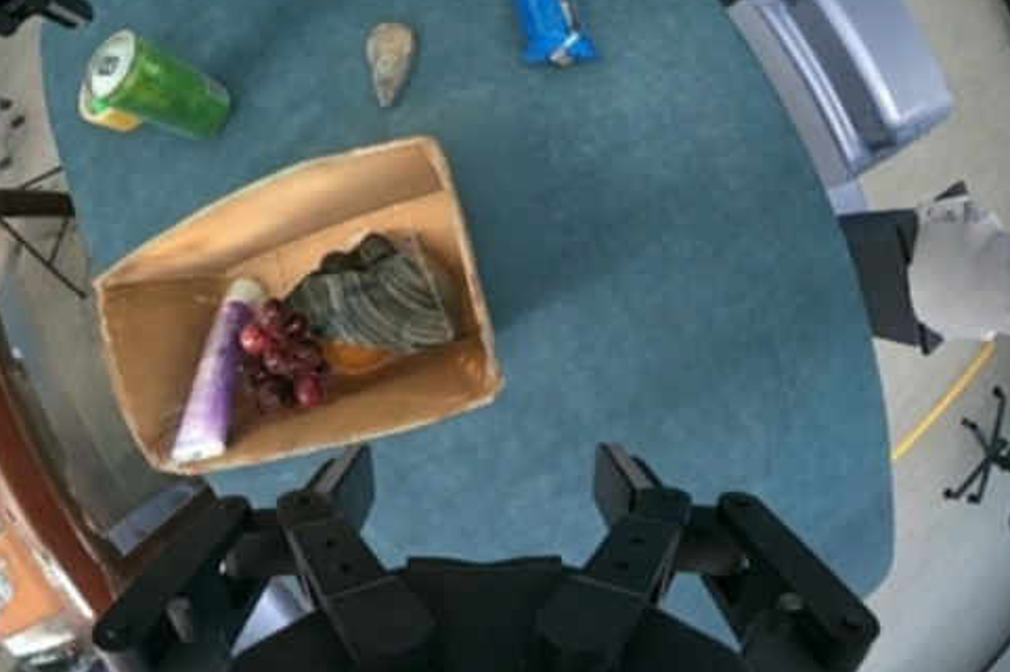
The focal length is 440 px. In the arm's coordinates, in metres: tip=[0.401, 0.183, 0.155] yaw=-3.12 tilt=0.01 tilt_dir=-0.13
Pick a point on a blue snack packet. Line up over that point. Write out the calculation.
Blue snack packet: at (556, 11)
Going straight down, the gripper lands at: (486, 353)
Offset right in the image ≈ 0.056 m
Offset up in the image ≈ 0.288 m
Image right, in the arm's axes = (cos(yaw), sin(yaw)) = (cos(-3.12), sin(-3.12)) = (-1.000, -0.022)
Image up, in the arm's axes = (-sin(yaw), cos(yaw)) = (0.022, -1.000)
Move = offset right * image right + offset up * image up = 0.056 * (-1.000, -0.022) + 0.288 * (0.022, -1.000) = (-0.050, -0.289) m
New position = tip + move = (0.401, 0.183) + (-0.050, -0.289) = (0.351, -0.106) m
Length of the move = sqrt((-0.050)^2 + (-0.289)^2) = 0.293 m
Already lined up (within 0.02 m)? 0.293 >= 0.02, so no
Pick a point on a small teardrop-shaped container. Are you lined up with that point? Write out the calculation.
Small teardrop-shaped container: at (392, 38)
Going straight down, the gripper lands at: (486, 353)
Offset right in the image ≈ -0.079 m
Offset up in the image ≈ 0.276 m
Image right, in the arm's axes = (cos(yaw), sin(yaw)) = (cos(-3.12), sin(-3.12)) = (-1.000, -0.022)
Image up, in the arm's axes = (-sin(yaw), cos(yaw)) = (0.022, -1.000)
Move = offset right * image right + offset up * image up = -0.079 * (-1.000, -0.022) + 0.276 * (0.022, -1.000) = (0.085, -0.274) m
New position = tip + move = (0.401, 0.183) + (0.085, -0.274) = (0.486, -0.091) m
Length of the move = sqrt(0.085^2 + (-0.274)^2) = 0.287 m
Lined up (within 0.02 m)? 0.287 >= 0.02, so no
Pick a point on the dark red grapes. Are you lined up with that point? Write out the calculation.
Dark red grapes: at (292, 371)
Going straight down, the gripper lands at: (486, 353)
Offset right in the image ≈ -0.124 m
Offset up in the image ≈ 0.008 m (as if seen from straight overhead; perspective puts the point's pixel below the landing spot)
Image right, in the arm's axes = (cos(yaw), sin(yaw)) = (cos(-3.12), sin(-3.12)) = (-1.000, -0.022)
Image up, in the arm's axes = (-sin(yaw), cos(yaw)) = (0.022, -1.000)
Move = offset right * image right + offset up * image up = -0.124 * (-1.000, -0.022) + 0.008 * (0.022, -1.000) = (0.124, -0.005) m
New position = tip + move = (0.401, 0.183) + (0.124, -0.005) = (0.525, 0.178) m
Length of the move = sqrt(0.124^2 + (-0.005)^2) = 0.124 m
Lined up (within 0.02 m)? 0.124 >= 0.02, so no
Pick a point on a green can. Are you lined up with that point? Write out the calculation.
Green can: at (116, 72)
Going straight down, the gripper lands at: (486, 353)
Offset right in the image ≈ -0.262 m
Offset up in the image ≈ 0.233 m
Image right, in the arm's axes = (cos(yaw), sin(yaw)) = (cos(-3.12), sin(-3.12)) = (-1.000, -0.022)
Image up, in the arm's axes = (-sin(yaw), cos(yaw)) = (0.022, -1.000)
Move = offset right * image right + offset up * image up = -0.262 * (-1.000, -0.022) + 0.233 * (0.022, -1.000) = (0.267, -0.227) m
New position = tip + move = (0.401, 0.183) + (0.267, -0.227) = (0.668, -0.044) m
Length of the move = sqrt(0.267^2 + (-0.227)^2) = 0.350 m
Lined up (within 0.02 m)? 0.350 >= 0.02, so no
